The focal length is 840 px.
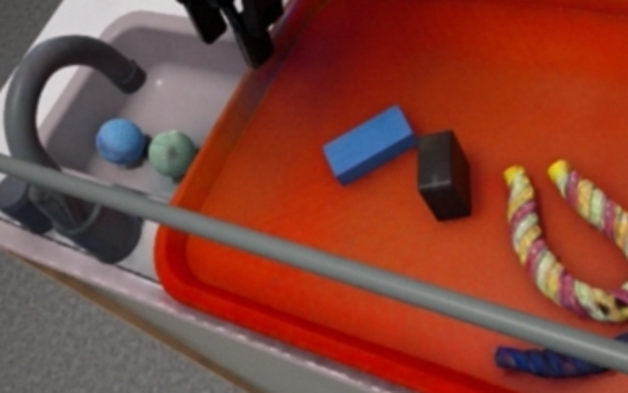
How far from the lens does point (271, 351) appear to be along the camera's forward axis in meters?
0.56

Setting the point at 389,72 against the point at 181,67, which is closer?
the point at 389,72

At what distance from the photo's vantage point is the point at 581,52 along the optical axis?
1.809 ft

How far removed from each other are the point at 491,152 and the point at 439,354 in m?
0.14

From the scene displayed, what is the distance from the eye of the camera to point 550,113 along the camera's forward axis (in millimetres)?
539

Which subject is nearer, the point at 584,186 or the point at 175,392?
the point at 584,186

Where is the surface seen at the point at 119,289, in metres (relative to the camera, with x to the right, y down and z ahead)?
(-0.142, 0.068, 0.633)

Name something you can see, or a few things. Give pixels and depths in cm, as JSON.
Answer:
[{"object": "blue block", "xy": [353, 163], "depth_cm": 56.9}, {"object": "faucet", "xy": [26, 147], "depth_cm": 57.1}, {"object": "black box", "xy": [436, 163], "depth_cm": 50.6}, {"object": "blue ball", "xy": [111, 139], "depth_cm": 76.1}, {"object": "green ball", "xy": [175, 155], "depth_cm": 72.6}]

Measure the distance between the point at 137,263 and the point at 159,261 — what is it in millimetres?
44

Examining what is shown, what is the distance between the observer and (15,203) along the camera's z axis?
67.0 centimetres

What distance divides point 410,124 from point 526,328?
0.34 metres

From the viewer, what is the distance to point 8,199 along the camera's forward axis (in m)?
0.67

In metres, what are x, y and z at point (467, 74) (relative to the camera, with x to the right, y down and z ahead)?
(0.107, -0.086, 0.585)

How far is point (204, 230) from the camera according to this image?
33.7cm

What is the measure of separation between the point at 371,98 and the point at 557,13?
144 mm

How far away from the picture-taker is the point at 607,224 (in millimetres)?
467

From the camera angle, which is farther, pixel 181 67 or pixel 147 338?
pixel 147 338

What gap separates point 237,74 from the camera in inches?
30.09
